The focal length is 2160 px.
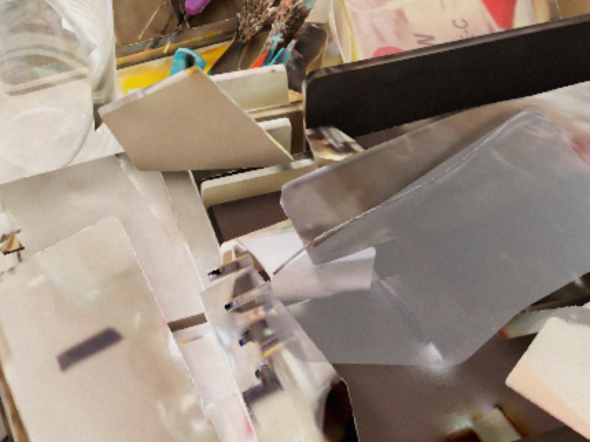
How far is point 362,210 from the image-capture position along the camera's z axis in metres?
0.84

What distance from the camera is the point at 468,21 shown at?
960 mm

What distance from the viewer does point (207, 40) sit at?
1.00m

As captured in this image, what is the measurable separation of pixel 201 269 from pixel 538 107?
0.15 meters

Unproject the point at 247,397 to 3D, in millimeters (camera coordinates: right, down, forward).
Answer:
(-18, 66, 818)

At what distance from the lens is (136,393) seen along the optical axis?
0.82 metres

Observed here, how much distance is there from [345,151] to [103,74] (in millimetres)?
104

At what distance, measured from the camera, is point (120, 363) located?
0.83 meters

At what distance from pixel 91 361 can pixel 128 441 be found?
0.04 metres

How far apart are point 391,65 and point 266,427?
17.1cm

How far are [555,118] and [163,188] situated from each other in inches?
6.33

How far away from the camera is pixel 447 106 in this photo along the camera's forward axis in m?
0.92

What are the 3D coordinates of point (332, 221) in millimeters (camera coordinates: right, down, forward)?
(15, 0, 836)

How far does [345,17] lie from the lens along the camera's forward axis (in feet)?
3.19

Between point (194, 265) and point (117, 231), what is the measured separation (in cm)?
3.4

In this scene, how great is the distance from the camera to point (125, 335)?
837 mm

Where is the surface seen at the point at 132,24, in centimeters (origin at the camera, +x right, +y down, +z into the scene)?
(-7.6, -9.2, 100.3)

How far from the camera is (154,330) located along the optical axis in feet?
2.75
